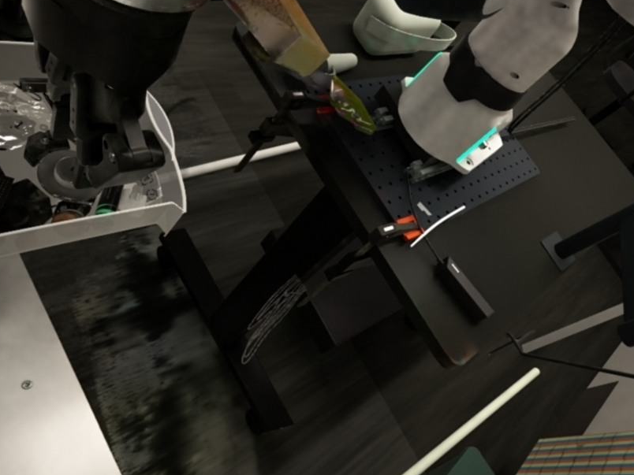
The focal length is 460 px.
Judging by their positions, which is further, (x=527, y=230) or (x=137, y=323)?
(x=137, y=323)

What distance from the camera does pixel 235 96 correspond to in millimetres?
1851

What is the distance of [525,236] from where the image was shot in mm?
811

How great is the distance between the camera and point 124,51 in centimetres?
22.9

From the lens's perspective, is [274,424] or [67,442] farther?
[274,424]

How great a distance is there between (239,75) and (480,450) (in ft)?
5.582

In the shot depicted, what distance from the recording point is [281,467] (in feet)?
4.184

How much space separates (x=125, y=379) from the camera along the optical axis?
1.205 m

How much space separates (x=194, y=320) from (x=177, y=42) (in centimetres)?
119.3

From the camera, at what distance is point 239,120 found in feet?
5.912

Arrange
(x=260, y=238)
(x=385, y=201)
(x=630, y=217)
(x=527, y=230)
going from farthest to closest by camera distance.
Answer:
1. (x=260, y=238)
2. (x=527, y=230)
3. (x=630, y=217)
4. (x=385, y=201)

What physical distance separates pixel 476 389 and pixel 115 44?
1789mm

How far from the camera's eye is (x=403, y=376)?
160.2cm

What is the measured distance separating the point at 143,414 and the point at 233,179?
0.812 metres

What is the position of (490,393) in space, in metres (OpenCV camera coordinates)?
(0.667, 0.600, 1.751)

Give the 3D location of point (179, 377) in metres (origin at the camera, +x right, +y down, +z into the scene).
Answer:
(-0.366, 0.376, 1.265)

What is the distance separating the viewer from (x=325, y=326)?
1319mm
